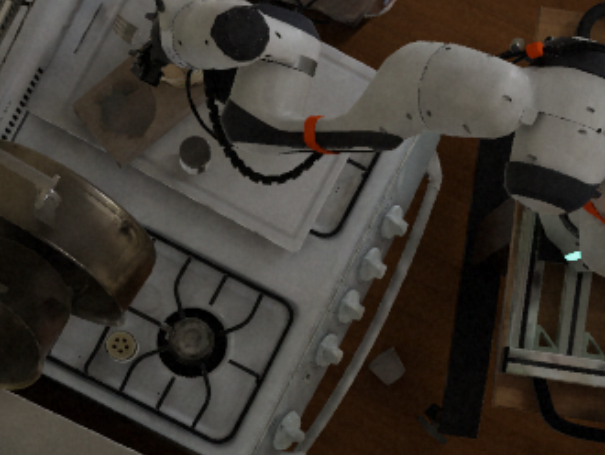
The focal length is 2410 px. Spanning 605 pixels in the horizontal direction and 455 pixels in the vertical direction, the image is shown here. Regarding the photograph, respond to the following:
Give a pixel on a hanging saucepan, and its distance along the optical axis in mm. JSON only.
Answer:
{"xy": [24, 290], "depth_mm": 2573}

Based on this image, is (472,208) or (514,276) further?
(472,208)

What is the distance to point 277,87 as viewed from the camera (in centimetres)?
303.0

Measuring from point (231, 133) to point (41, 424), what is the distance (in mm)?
514

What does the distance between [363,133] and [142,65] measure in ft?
1.403

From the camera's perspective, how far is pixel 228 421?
3.475m

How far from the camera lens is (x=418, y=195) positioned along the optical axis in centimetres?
443.8

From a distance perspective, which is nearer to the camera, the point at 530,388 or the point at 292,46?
the point at 292,46

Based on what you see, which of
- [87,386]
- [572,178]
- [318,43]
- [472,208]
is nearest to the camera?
[572,178]

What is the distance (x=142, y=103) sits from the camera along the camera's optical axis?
11.331ft

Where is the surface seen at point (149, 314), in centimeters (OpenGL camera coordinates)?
(-22.1, -12.6, -349.0)

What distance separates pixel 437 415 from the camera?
4.310 m

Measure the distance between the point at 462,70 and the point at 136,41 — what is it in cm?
64.5

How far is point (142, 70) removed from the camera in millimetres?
3199

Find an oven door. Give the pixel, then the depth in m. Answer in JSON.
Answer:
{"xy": [303, 446], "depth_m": 3.623}

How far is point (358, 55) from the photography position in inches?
175.41

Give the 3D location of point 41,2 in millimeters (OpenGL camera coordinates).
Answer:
(-368, 317, -3403)

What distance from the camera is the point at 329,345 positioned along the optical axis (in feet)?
11.517

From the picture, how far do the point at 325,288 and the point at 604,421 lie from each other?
464 mm
